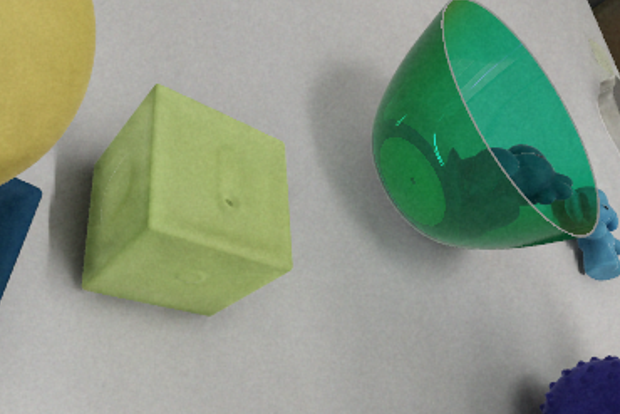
Camera-to-light green block at 215,175 range (centimeters)?
17.9 cm
For this image, determine the depth of the green bowl at 483,87. I need it in centimeters.
36.9 cm
The light green block at 215,175: how wide (centimeters)?
7.6 cm
